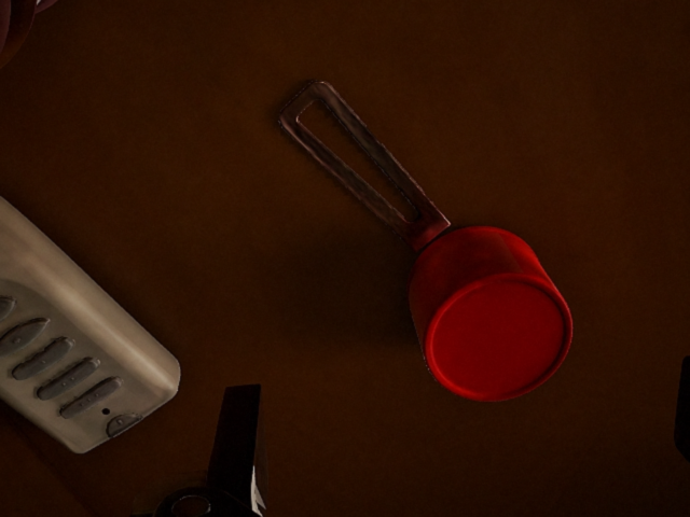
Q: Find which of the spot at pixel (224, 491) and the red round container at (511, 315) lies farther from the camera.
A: red round container at (511, 315)
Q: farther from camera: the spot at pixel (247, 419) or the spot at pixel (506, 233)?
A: spot at pixel (506, 233)
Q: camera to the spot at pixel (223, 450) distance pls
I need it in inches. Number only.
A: 5.0
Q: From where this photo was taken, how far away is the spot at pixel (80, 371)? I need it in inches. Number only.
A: 10.1
